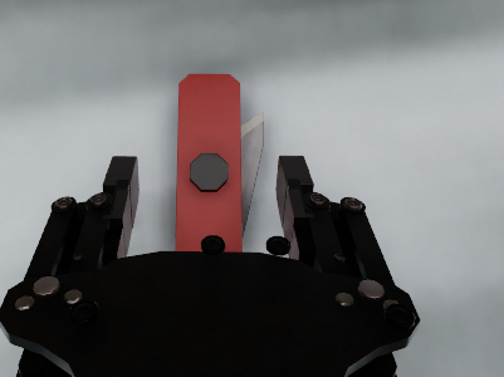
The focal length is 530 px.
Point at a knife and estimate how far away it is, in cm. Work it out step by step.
Position in the image: (215, 194)
Edge pixels: (177, 162), (260, 164)
Size in the image = sqrt((260 - 177)^2 + (164 - 162)^2) = 83 px
Real size ≈ 3.2 cm
Depth = focal length * real size / size in the image = 530 * 3.2 / 83 = 20.4 cm
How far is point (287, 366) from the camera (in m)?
0.103
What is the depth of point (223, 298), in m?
0.118
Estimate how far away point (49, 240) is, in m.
0.140
